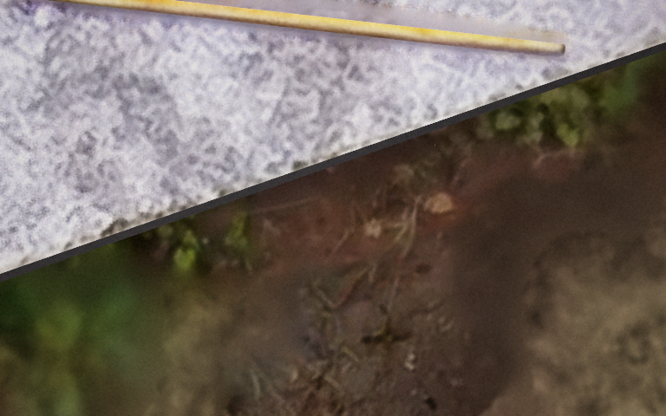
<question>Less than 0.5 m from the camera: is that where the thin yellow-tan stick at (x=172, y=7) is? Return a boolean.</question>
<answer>True</answer>
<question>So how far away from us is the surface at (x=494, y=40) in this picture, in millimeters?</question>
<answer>265 mm.</answer>
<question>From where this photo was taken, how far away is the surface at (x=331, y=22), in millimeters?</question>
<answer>266 mm.</answer>
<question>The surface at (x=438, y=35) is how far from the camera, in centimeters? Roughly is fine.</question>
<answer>27 cm.</answer>
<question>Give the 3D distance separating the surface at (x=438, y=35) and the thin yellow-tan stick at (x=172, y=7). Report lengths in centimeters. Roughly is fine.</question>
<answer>11 cm.</answer>
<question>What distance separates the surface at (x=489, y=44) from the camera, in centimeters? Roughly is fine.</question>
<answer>27 cm.</answer>
